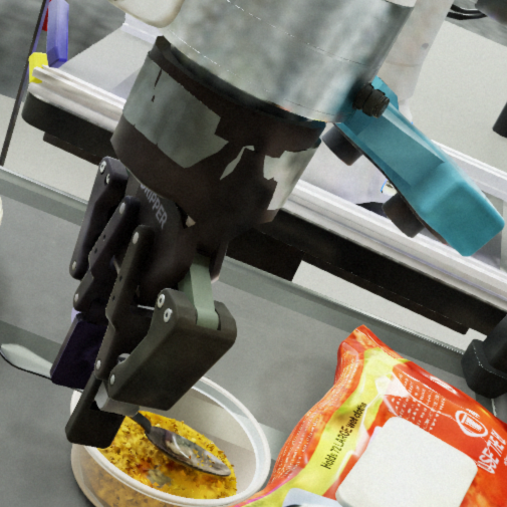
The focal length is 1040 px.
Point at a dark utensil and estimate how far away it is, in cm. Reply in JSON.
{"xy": [181, 445], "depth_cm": 61.3}
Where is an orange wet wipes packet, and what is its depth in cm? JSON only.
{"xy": [410, 494], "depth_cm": 58.8}
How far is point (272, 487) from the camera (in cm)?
57.4
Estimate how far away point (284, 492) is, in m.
0.566
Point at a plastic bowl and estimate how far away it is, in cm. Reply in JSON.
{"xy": [133, 503], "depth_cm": 54.9}
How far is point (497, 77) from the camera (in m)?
1.650
